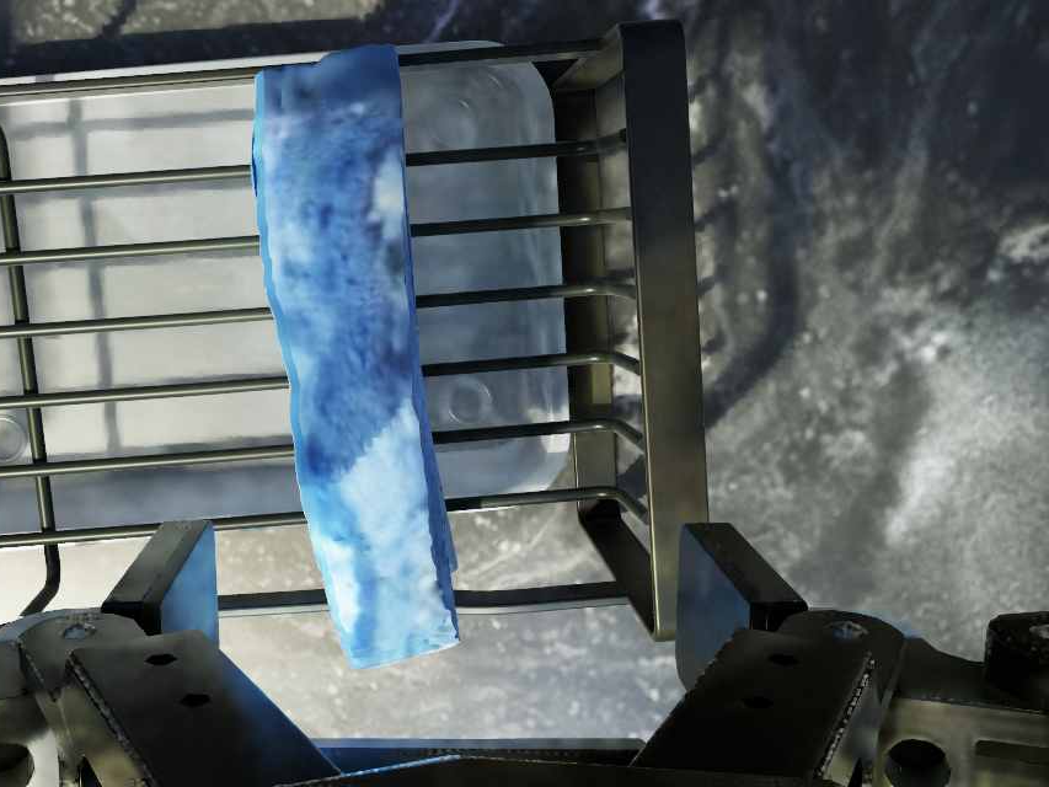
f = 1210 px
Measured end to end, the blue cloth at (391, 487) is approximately 10 centimeters.
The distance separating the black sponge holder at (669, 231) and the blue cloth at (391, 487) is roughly 6 centimeters.
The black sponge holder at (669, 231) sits 21 centimeters from the camera.
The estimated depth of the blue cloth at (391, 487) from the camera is 20 centimeters.
